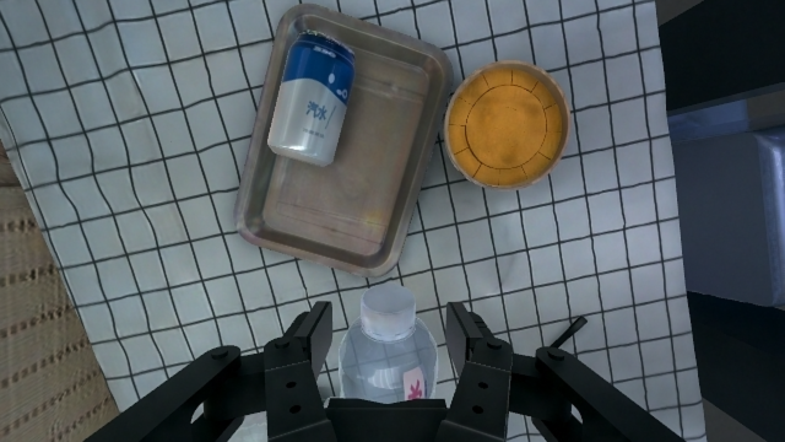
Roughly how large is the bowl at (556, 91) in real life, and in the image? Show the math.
Real span ≈ 11.7 cm
Edge pixels: (507, 60), (507, 191)
Span in the image = 191 - 60 = 131 px
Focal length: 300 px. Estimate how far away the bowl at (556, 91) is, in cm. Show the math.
Depth = focal length · real span / span in the image = 300 · 11.7 / 131 = 26.8 cm
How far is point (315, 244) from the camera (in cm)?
33.7
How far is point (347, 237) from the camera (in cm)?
34.0
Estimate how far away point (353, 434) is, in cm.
6.9
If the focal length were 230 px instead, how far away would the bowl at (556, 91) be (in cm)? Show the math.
Depth = focal length · real span / span in the image = 230 · 11.7 / 131 = 20.5 cm
